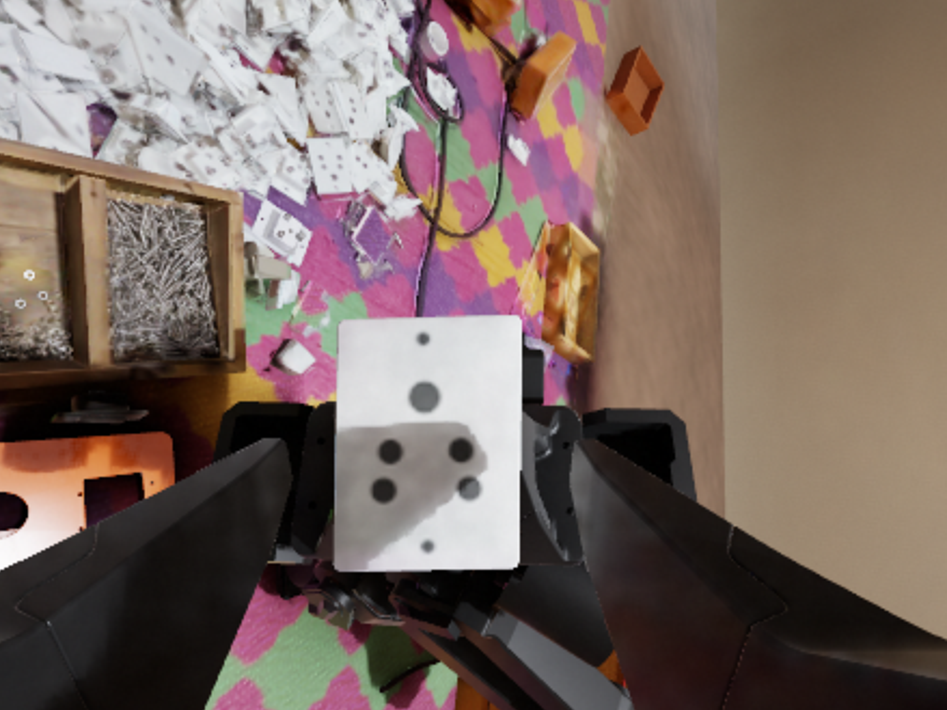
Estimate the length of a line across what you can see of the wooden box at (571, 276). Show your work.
Physical size ≈ 25.2 cm
Opposite edges: (567, 360), (575, 227)
Size in the image = √((575 - 567)² + (360 - 227)²) = 133 px
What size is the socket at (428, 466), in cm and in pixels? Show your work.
Physical size ≈ 5.7 cm
Opposite edges: (428, 317), (428, 569)
Size in the image = 569 - 317 = 252 px
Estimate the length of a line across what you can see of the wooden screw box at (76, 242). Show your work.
Physical size ≈ 15.0 cm
Opposite edges: (76, 153), (76, 383)
Size in the image = 383 - 153 = 230 px
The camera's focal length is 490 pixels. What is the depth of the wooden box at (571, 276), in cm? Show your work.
Distance from the camera = focal length × physical size / size in the image = 490 × 25.2 / 133 = 92.8 cm
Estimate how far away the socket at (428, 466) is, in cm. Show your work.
Distance from the camera = focal length × physical size / size in the image = 490 × 5.7 / 252 = 11.1 cm
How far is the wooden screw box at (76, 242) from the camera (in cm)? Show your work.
Distance from the camera = focal length × physical size / size in the image = 490 × 15.0 / 230 = 32.0 cm
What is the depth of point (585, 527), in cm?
8.6
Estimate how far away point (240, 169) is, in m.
0.464
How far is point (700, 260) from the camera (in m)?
1.763
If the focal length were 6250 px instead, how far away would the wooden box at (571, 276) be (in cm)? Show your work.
Distance from the camera = focal length × physical size / size in the image = 6250 × 25.2 / 133 = 1184.2 cm
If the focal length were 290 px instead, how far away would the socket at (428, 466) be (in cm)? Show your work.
Distance from the camera = focal length × physical size / size in the image = 290 × 5.7 / 252 = 6.6 cm
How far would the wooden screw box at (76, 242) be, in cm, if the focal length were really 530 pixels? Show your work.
Distance from the camera = focal length × physical size / size in the image = 530 × 15.0 / 230 = 34.6 cm
